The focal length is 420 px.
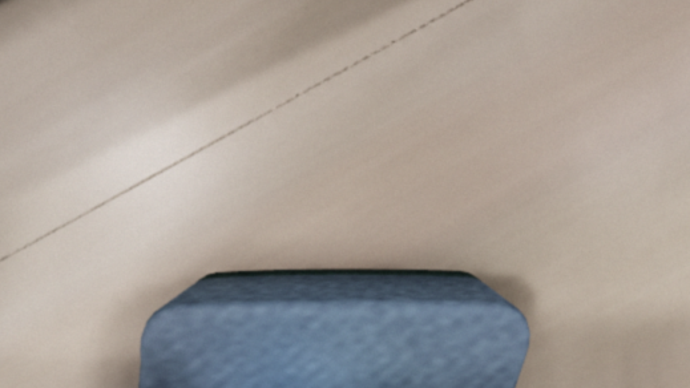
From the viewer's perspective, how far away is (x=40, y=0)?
9.7 centimetres

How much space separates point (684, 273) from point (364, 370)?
0.085 m

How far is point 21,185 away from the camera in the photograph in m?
0.099

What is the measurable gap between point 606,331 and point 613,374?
11 mm

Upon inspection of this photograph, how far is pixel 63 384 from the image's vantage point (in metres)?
0.100

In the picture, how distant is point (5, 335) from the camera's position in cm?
10.0

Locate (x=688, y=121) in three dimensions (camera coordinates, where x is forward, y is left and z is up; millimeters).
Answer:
(99, -80, 16)

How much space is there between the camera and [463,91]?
9.8 cm

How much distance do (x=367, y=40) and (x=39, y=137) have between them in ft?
0.259

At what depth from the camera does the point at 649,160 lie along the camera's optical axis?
0.099 meters

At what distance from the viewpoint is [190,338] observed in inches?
2.81

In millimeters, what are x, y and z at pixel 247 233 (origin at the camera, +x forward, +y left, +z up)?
(99, 23, -10)

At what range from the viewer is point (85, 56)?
98mm

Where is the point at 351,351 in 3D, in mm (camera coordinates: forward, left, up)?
(71, -1, -28)

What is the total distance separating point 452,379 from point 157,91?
0.088 metres

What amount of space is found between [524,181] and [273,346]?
0.068m

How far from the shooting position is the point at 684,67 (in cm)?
9.9

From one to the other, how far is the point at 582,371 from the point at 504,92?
0.234ft
